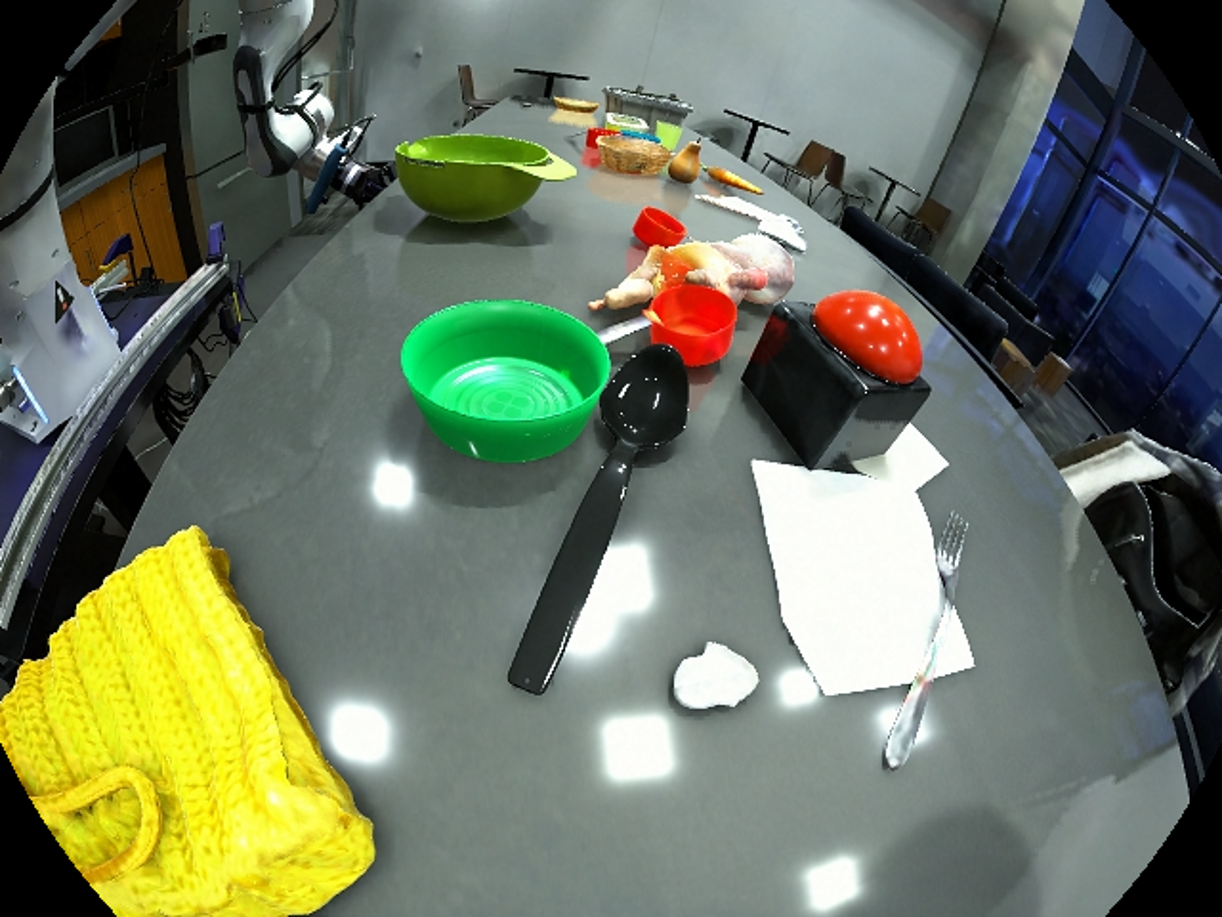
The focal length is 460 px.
[request] which one closer to camera, the white napkin seen at 837,589 or the lime green mixing bowl seen at 464,184?
[reply] The white napkin
[request] Determine the distance from the green small bowl seen at 520,362 to the black spoon seen at 646,400.
[reply] 9.4 cm
[request] So how far away from us is the green small bowl seen at 520,362 in this picture?
[reply] 31.9 cm
[request] gripper aperture needed for the green small bowl seen at 520,362?
[reply] 11.9 cm
[request] What's the range from the camera to the red measuring cup seen at 705,316?
[reply] 38.9 cm
